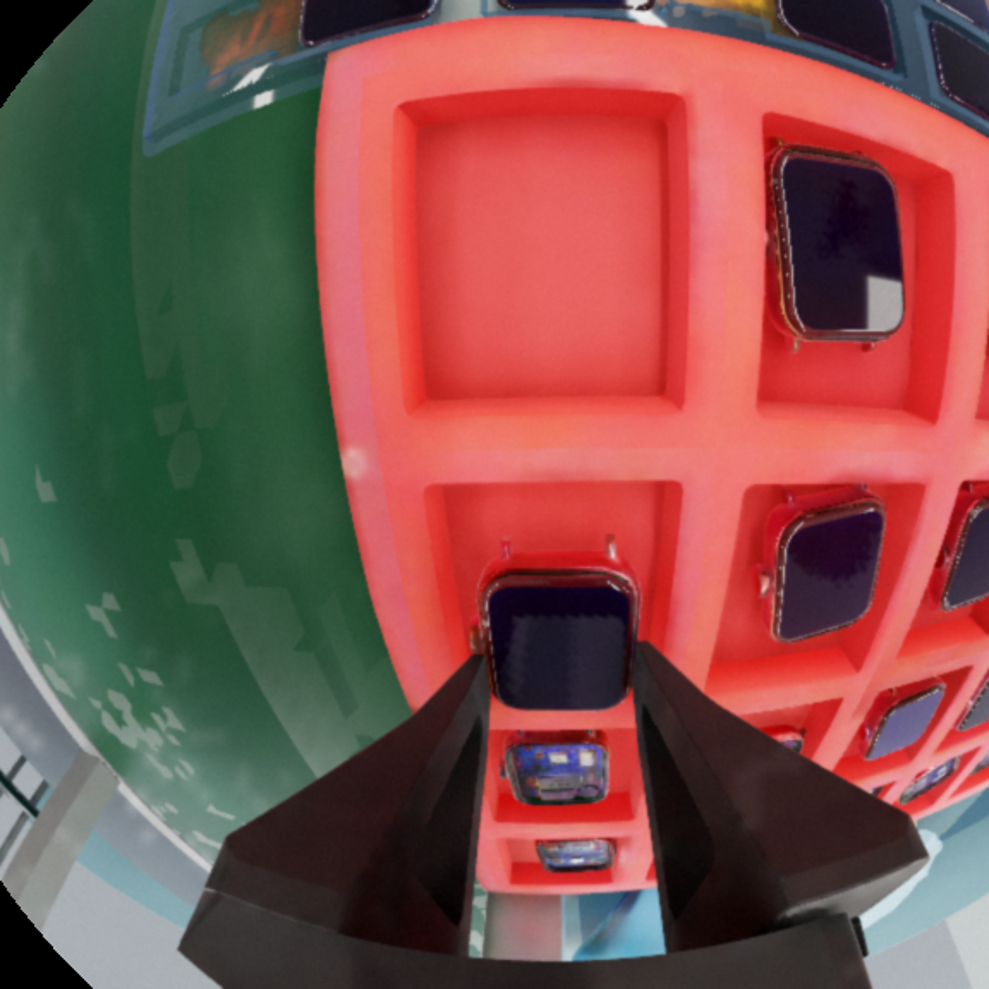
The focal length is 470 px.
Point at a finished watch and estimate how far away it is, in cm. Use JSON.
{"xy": [531, 646], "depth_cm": 10.1}
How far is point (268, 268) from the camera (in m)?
0.102
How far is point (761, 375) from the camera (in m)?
0.102
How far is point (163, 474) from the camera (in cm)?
12.6
